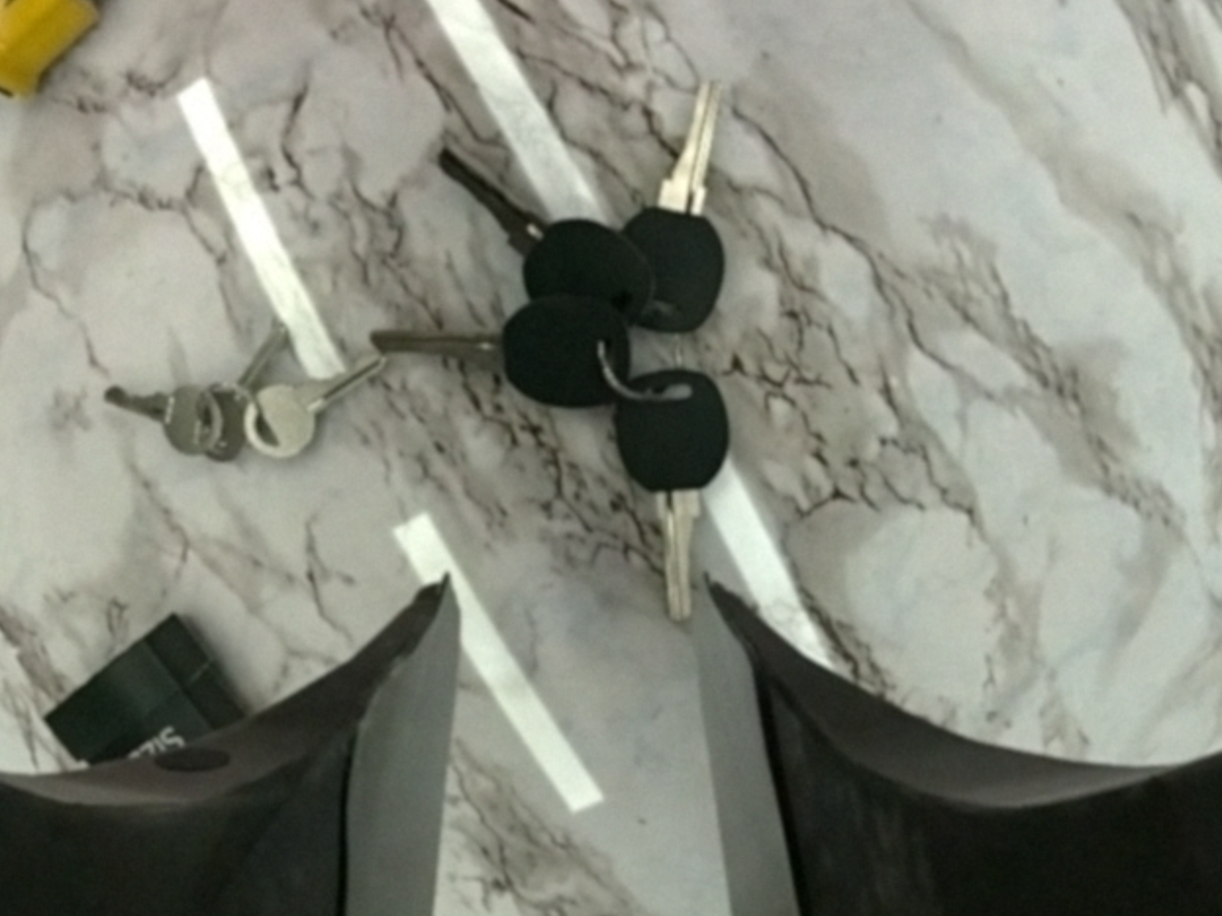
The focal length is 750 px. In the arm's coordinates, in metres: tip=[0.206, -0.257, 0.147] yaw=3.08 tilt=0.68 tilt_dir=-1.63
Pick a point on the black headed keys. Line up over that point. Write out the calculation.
Black headed keys: pixel (546, 365)
Where the gripper would land: (588, 506)
Gap right in the picture ≈ -0.009 m
Gap up in the picture ≈ 0.035 m
Picture right, in the arm's axes = (cos(yaw), sin(yaw)) = (cos(3.08), sin(3.08)) = (-0.998, 0.062)
Picture up, in the arm's axes = (-sin(yaw), cos(yaw)) = (-0.062, -0.998)
Move = gap right · picture right + gap up · picture up = -0.009 · (-0.998, 0.062) + 0.035 · (-0.062, -0.998) = (0.007, -0.035) m
Goal = tip + move = (0.206, -0.257) + (0.007, -0.035) = (0.213, -0.292) m
Distance to move = √(0.007² + (-0.035)²) = 0.036 m
Lined up to begin with (within 0.02 m)? 0.036 ≥ 0.02, so no
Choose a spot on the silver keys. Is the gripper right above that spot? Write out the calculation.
Silver keys: pixel (195, 412)
Where the gripper would land: (588, 506)
Gap right in the picture ≈ -0.101 m
Gap up in the picture ≈ 0.024 m
Picture right, in the arm's axes = (cos(yaw), sin(yaw)) = (cos(3.08), sin(3.08)) = (-0.998, 0.062)
Picture up, in the arm's axes = (-sin(yaw), cos(yaw)) = (-0.062, -0.998)
Move = gap right · picture right + gap up · picture up = -0.101 · (-0.998, 0.062) + 0.024 · (-0.062, -0.998) = (0.099, -0.030) m
Goal = tip + move = (0.206, -0.257) + (0.099, -0.030) = (0.305, -0.287) m
Distance to move = √(0.099² + (-0.030)²) = 0.103 m
Lined up (within 0.02 m)? 0.103 ≥ 0.02, so no
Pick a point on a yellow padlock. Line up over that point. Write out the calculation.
Yellow padlock: pixel (16, 36)
Where the gripper would land: (588, 506)
Gap right in the picture ≈ -0.156 m
Gap up in the picture ≈ 0.129 m
Picture right, in the arm's axes = (cos(yaw), sin(yaw)) = (cos(3.08), sin(3.08)) = (-0.998, 0.062)
Picture up, in the arm's axes = (-sin(yaw), cos(yaw)) = (-0.062, -0.998)
Move = gap right · picture right + gap up · picture up = -0.156 · (-0.998, 0.062) + 0.129 · (-0.062, -0.998) = (0.148, -0.138) m
Goal = tip + move = (0.206, -0.257) + (0.148, -0.138) = (0.354, -0.395) m
Distance to move = √(0.148² + (-0.138)²) = 0.202 m
Lined up to begin with (within 0.02 m)? 0.202 ≥ 0.02, so no
